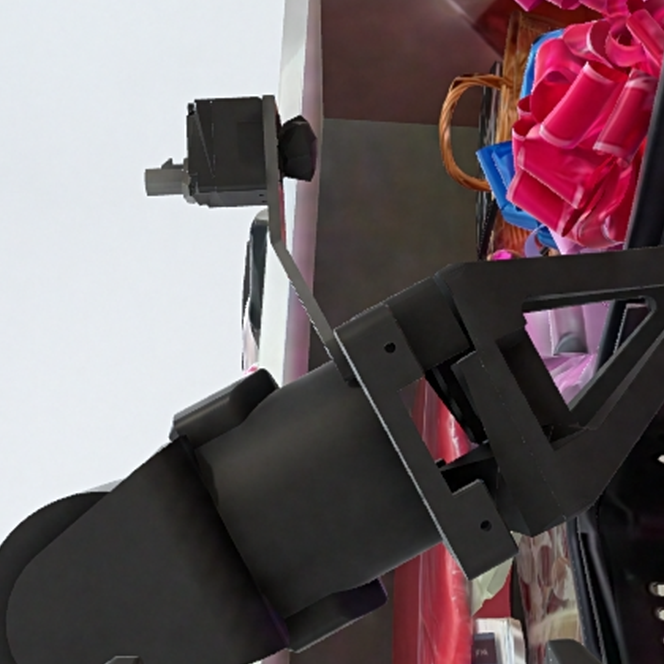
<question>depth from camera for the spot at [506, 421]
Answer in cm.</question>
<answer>~25.0 centimetres</answer>
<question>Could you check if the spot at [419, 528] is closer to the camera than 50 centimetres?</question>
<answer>Yes</answer>
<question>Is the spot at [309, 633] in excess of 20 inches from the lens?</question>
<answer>No</answer>
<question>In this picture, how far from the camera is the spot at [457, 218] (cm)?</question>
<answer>~117.5 centimetres</answer>
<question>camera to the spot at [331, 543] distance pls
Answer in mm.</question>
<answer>~260 millimetres</answer>
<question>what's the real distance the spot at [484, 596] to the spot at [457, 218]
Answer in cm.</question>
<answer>~55.0 centimetres</answer>
